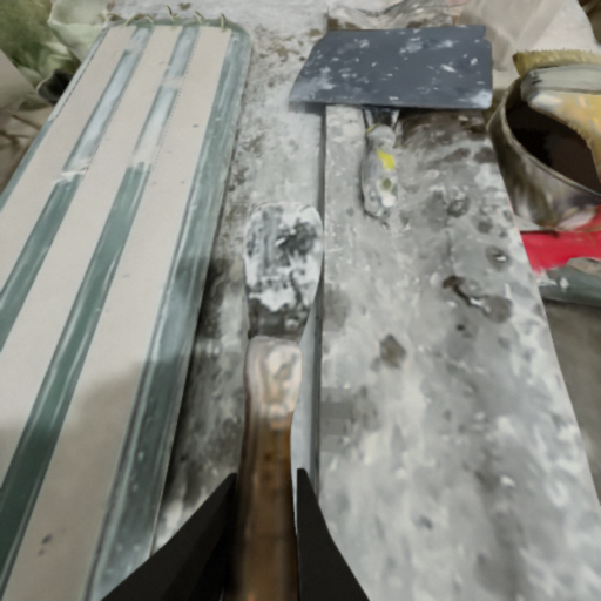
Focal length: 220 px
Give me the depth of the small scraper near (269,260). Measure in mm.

114 millimeters, roughly.

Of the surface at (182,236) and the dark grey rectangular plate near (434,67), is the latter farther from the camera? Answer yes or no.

yes

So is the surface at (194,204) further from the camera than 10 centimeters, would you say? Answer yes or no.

yes

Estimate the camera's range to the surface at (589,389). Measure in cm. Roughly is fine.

The surface at (589,389) sits about 17 centimeters away.

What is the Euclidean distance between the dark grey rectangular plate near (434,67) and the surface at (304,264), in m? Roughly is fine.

~0.32 meters

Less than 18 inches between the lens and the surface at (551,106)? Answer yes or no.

yes

